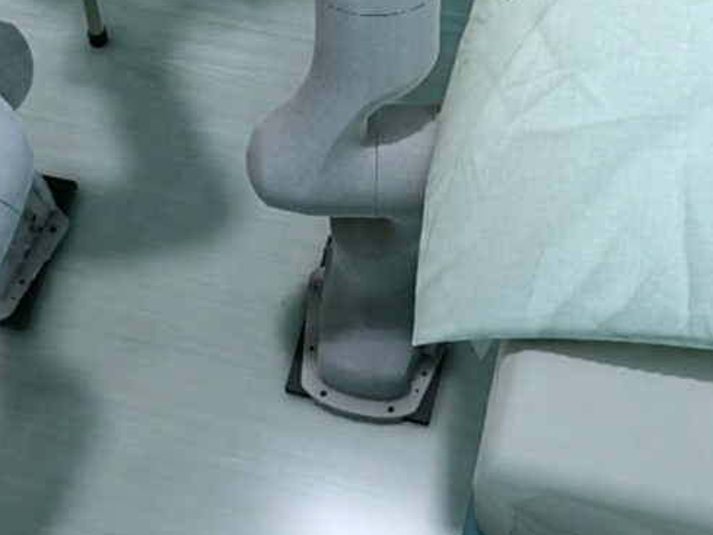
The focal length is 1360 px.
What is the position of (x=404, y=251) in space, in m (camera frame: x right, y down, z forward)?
(0.048, -0.016, 1.381)

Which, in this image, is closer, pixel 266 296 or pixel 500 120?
pixel 500 120

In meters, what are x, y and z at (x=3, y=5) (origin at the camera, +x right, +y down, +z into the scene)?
(-0.481, -0.358, 1.835)

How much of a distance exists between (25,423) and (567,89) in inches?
31.29

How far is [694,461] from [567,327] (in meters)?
0.143

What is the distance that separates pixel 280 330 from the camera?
1.621 m

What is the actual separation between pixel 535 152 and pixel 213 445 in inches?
24.26

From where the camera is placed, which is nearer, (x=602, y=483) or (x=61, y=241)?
(x=602, y=483)

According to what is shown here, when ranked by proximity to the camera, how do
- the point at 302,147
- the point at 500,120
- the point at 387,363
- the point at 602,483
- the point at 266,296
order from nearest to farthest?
the point at 602,483, the point at 500,120, the point at 302,147, the point at 387,363, the point at 266,296

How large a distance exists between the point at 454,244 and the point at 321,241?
1.694 feet

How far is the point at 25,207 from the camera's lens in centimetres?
160.4

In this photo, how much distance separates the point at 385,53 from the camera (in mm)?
1174

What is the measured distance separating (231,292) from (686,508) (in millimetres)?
712

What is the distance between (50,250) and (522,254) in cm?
74.5

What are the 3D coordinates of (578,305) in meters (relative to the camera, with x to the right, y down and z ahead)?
(0.175, 0.030, 1.089)

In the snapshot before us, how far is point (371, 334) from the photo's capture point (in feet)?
4.934

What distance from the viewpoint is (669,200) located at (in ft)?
3.477

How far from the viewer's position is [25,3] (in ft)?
6.017

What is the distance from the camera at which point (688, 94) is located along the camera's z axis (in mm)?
1077

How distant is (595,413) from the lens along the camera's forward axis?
3.643 feet

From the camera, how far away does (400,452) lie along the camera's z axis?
1554mm

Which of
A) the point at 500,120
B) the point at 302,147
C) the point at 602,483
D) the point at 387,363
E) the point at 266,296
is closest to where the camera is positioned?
the point at 602,483

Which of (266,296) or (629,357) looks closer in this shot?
(629,357)
